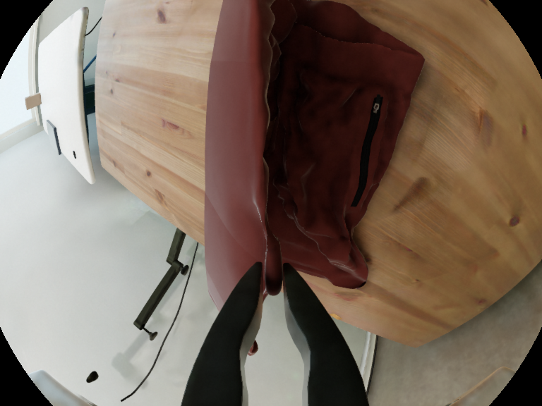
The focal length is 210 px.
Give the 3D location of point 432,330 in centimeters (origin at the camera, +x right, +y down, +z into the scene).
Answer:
(41.1, 32.3, 33.3)

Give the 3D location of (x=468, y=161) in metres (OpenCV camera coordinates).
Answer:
(0.253, -0.054, 0.173)

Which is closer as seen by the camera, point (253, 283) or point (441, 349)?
point (253, 283)

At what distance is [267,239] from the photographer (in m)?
0.110

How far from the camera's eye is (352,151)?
0.226 metres

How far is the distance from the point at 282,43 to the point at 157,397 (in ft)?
2.755

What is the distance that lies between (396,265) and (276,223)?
0.220 meters

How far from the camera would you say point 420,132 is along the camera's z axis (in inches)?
7.50

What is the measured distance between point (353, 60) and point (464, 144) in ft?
0.569

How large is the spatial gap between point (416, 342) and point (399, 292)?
277 mm

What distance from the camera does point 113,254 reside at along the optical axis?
2.048ft

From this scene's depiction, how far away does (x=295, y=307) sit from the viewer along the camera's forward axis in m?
0.081

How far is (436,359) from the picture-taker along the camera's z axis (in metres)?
0.328

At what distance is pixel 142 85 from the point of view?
1.017ft

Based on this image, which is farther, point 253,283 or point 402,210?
point 402,210

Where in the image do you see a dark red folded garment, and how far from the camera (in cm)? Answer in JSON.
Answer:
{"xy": [267, 48], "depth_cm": 7.7}

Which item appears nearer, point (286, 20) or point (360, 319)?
point (286, 20)

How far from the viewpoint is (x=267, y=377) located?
0.493 metres
